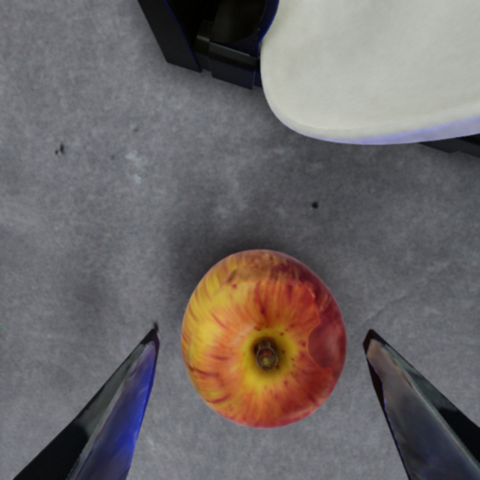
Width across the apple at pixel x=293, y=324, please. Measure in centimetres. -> 6.4 cm
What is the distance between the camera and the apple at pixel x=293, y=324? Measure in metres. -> 0.096 m
